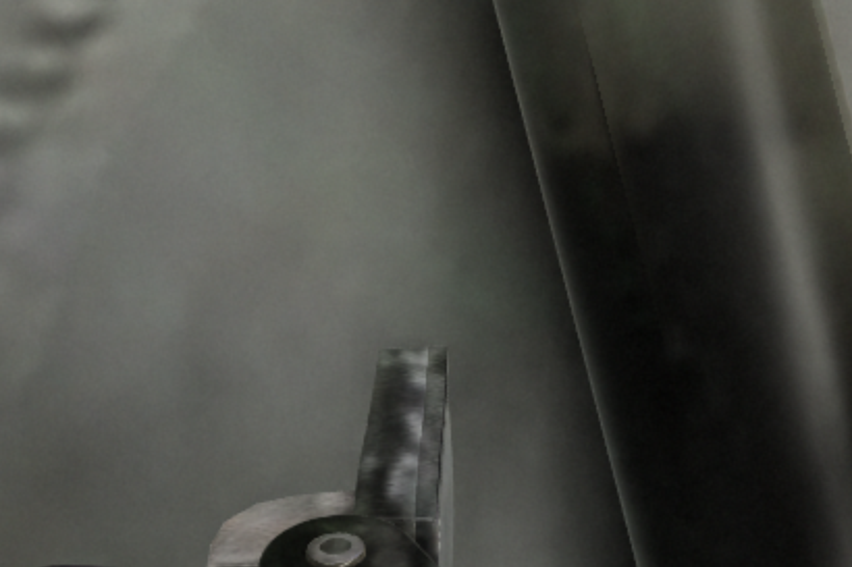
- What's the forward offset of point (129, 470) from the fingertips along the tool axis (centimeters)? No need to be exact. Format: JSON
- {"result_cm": 2}
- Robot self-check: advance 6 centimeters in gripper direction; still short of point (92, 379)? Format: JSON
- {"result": false}
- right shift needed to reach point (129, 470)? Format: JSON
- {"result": false}
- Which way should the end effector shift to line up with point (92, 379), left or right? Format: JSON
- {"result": "left"}
